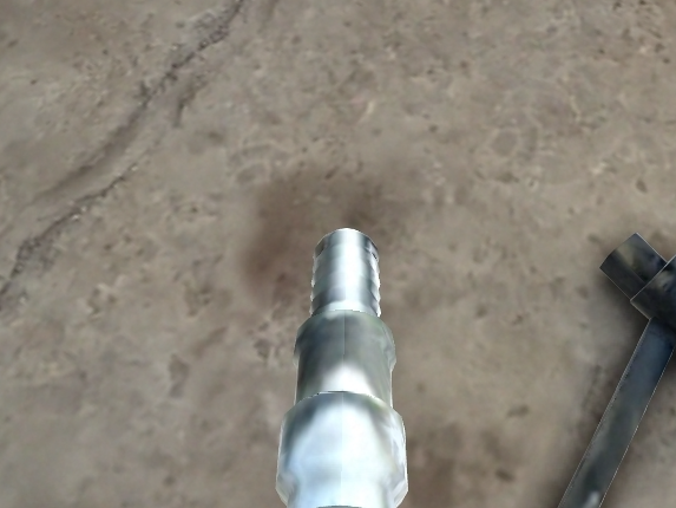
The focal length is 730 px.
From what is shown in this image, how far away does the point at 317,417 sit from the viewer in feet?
0.306

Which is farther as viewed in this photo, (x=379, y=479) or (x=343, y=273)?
(x=343, y=273)

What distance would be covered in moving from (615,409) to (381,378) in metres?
0.158

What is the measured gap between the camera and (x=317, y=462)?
0.292 feet

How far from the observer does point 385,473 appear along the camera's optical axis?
0.296 ft

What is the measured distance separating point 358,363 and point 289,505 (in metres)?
0.021

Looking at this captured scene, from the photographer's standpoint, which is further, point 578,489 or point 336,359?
point 578,489

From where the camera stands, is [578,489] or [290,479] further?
[578,489]

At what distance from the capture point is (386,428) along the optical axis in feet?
0.308

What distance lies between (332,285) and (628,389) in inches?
6.24

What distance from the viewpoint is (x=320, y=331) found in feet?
0.344

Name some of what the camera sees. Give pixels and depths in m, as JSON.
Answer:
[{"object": "spark plug", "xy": [342, 451], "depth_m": 0.089}]

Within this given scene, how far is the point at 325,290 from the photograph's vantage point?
4.48 inches

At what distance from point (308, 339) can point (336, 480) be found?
0.023 meters

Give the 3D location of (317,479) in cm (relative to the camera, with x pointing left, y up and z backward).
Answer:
(0.2, -2.7, -8.9)

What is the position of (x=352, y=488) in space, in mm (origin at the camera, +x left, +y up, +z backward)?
(-2, -28, -88)

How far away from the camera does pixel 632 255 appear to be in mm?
246

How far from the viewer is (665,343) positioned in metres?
0.239
